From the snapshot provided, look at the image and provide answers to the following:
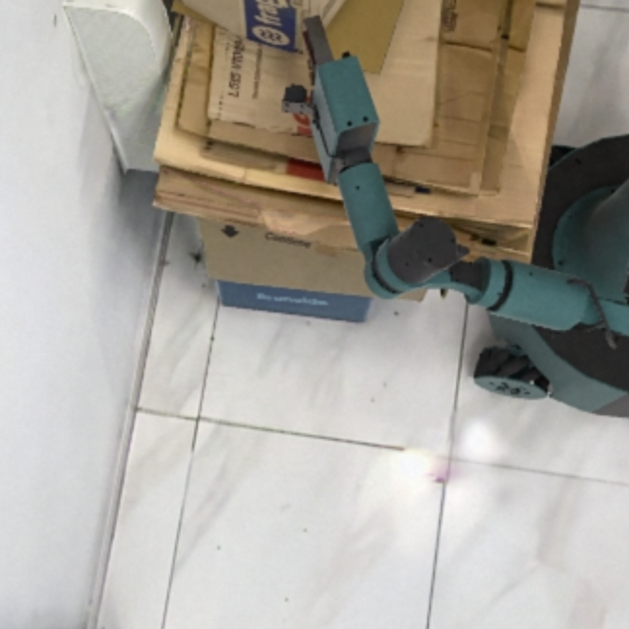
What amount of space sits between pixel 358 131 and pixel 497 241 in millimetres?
374

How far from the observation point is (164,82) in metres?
1.372

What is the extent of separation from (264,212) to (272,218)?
0.49 inches

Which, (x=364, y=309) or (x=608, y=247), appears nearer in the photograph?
(x=608, y=247)

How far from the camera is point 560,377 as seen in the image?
185.6cm

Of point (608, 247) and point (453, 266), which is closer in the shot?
point (453, 266)

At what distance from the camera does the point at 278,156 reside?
1291 mm

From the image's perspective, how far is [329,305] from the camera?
1.958 meters

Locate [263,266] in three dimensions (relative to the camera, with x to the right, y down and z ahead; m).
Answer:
(-0.087, -0.079, 1.709)

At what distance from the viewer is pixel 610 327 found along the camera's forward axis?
3.676ft

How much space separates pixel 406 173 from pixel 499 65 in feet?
0.656

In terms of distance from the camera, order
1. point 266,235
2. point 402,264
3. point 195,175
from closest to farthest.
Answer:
point 402,264 < point 195,175 < point 266,235

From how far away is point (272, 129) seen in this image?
1237mm

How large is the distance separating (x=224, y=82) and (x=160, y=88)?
183mm

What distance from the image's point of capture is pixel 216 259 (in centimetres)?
169.8

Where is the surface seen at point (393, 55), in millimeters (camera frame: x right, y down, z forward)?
(93, -314, 1275)

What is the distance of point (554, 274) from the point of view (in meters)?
1.086
